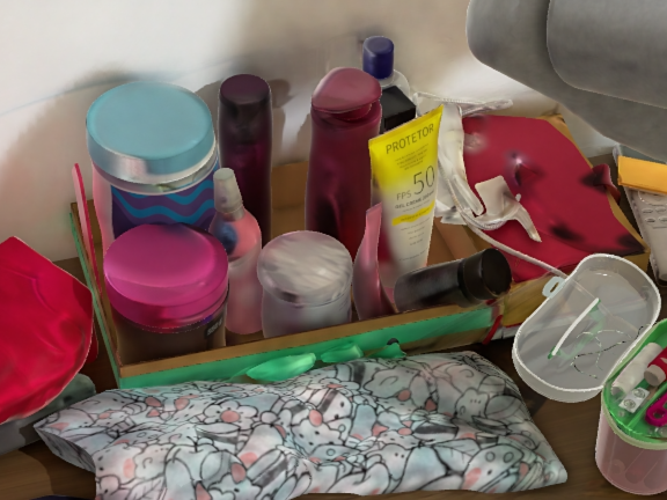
The jar seen at 173,296 has a depth from the camera of 4.1 ft.
The white thread spool seen at 635,367 lies at a distance from the surface at 255,264 of about 1.0 ft.
Along the camera's viewing axis, the white thread spool seen at 635,367 is 4.1 ft out.
The picture puts the surface at 255,264 at a depth of 4.3 ft.
